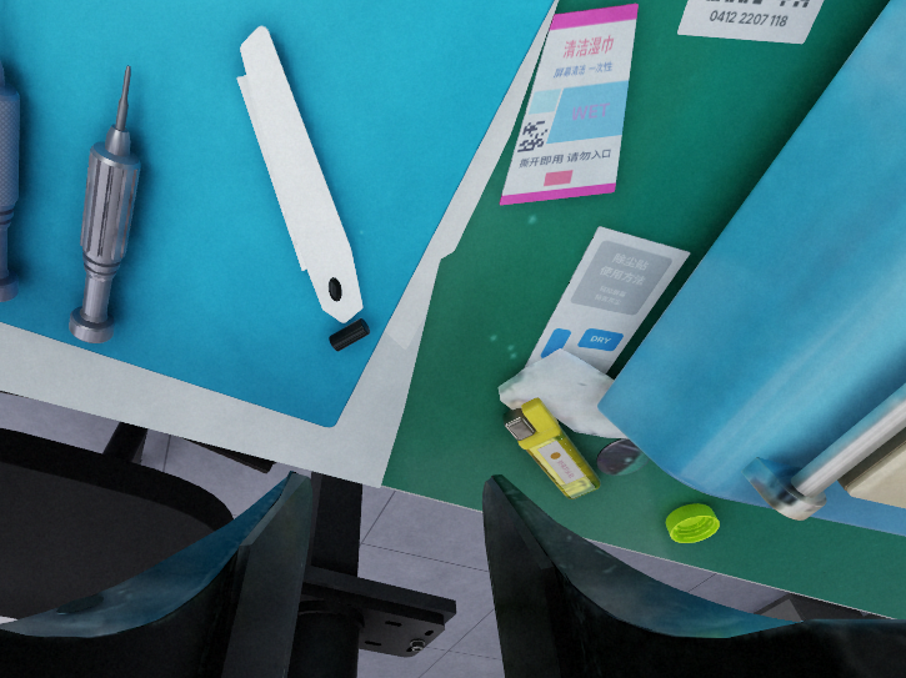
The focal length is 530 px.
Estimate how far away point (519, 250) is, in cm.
23.1
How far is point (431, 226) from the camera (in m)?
0.220
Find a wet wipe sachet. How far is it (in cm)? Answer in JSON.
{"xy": [572, 78], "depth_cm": 18.5}
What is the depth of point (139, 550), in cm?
82.7
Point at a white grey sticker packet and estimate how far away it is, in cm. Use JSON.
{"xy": [610, 280], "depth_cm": 24.0}
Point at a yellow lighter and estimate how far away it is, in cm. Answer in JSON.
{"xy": [562, 468], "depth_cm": 31.2}
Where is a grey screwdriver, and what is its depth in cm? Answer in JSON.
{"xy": [116, 215], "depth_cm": 20.0}
